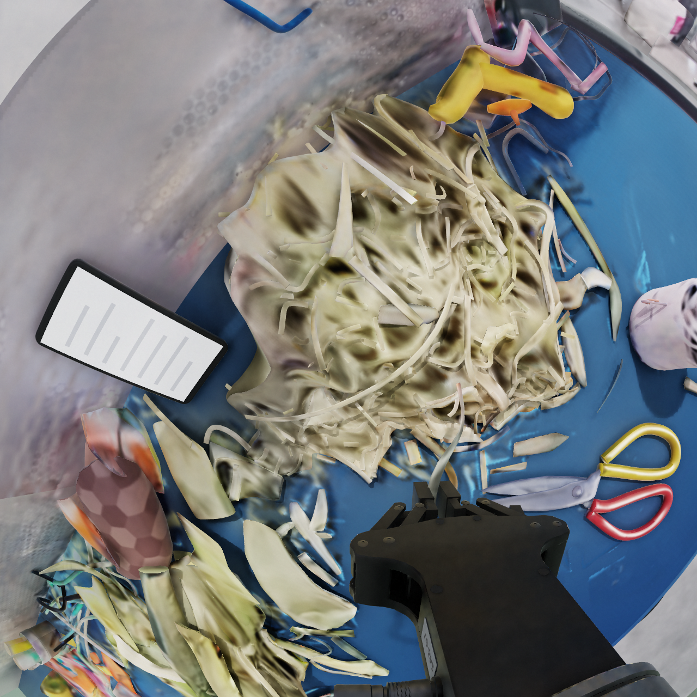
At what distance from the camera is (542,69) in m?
0.267

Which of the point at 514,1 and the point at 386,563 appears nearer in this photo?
the point at 386,563

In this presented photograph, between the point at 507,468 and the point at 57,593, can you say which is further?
the point at 57,593

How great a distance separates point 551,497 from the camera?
0.788 ft

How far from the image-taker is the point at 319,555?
0.278 meters

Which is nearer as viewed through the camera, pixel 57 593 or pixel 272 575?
pixel 272 575

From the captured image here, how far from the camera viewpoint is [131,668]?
310mm

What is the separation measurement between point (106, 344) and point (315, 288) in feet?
0.551

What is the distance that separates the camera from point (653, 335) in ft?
0.677

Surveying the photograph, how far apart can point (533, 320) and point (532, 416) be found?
8.0 centimetres

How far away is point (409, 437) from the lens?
0.893 feet

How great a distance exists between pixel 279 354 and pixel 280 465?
104 millimetres

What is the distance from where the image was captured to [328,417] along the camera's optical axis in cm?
26.3

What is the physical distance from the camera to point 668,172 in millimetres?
238

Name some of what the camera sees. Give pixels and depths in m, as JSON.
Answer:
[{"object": "thin pale husk scrap", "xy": [434, 477], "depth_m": 0.169}, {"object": "lit phone", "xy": [87, 303], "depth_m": 0.200}, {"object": "brown hexagon-patterned pouch", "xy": [145, 529], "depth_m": 0.246}, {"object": "husk shred", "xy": [572, 346], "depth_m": 0.250}]

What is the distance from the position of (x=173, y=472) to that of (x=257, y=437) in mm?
102

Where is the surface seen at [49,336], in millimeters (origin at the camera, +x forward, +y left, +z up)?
(190, 219, 9)

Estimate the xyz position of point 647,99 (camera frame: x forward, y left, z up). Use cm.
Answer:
(24.2, -37.6, 31.3)
